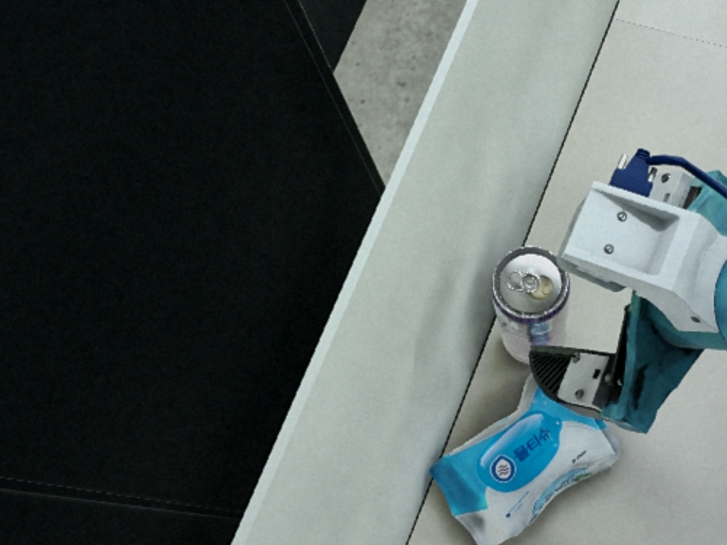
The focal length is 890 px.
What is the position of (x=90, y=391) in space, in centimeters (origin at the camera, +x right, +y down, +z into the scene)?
(-23.9, 10.5, 80.5)

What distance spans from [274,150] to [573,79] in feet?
1.172

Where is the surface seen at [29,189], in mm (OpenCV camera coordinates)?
(-235, -58, 650)

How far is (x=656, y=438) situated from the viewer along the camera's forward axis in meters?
0.721

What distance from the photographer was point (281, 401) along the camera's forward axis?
1256 millimetres

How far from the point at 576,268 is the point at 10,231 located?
400 millimetres

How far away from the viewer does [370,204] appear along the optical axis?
4.389 ft

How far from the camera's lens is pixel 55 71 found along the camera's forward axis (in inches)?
25.06

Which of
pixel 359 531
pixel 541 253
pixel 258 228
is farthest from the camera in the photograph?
pixel 258 228

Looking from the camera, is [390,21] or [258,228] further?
[390,21]

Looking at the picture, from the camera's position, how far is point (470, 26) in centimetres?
42.9

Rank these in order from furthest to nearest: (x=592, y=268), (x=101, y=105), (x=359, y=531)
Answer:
(x=101, y=105) > (x=359, y=531) > (x=592, y=268)

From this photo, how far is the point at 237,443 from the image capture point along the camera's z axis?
1.158 meters

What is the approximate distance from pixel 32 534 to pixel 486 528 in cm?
39.5

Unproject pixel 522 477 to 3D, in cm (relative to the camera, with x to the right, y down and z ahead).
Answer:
(12.3, 15.8, 68.0)

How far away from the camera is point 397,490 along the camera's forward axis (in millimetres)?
633

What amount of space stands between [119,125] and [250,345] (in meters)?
0.430

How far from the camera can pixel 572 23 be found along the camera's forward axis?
67.3 cm

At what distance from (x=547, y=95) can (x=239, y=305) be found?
48.5cm

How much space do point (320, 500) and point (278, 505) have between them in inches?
2.52

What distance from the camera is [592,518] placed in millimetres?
713

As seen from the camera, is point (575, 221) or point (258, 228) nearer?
point (575, 221)

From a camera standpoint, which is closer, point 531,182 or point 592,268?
point 592,268
